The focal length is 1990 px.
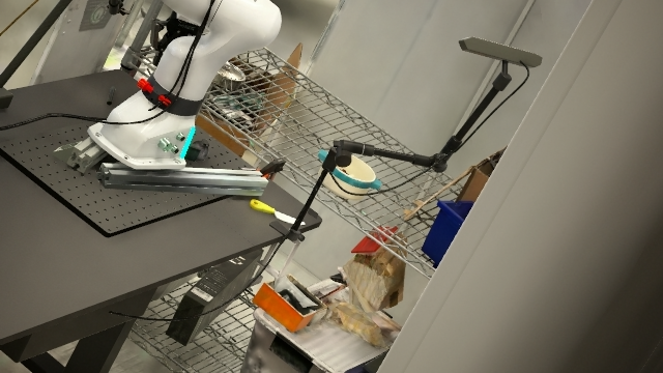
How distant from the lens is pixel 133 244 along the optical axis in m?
3.81

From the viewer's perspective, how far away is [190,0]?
388.6 cm

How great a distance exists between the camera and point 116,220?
12.568 ft

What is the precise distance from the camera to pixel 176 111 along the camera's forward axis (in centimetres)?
396.7

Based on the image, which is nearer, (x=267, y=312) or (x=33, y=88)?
(x=33, y=88)

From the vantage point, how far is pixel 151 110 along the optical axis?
12.985 ft

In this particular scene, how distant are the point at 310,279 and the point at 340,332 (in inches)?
36.31

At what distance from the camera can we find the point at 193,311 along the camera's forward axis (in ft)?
15.83

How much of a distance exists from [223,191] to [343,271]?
3.008 feet

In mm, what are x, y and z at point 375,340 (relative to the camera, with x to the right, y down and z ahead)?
(109, 380, 4928)

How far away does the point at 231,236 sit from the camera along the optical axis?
13.190ft

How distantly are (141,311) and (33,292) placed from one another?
50.1cm

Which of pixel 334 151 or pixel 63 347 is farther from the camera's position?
pixel 63 347

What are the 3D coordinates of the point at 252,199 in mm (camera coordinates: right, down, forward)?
(-167, 27, 4213)

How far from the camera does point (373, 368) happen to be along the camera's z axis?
4.75m

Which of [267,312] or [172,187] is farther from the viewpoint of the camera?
[267,312]

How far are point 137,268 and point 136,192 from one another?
0.913 feet
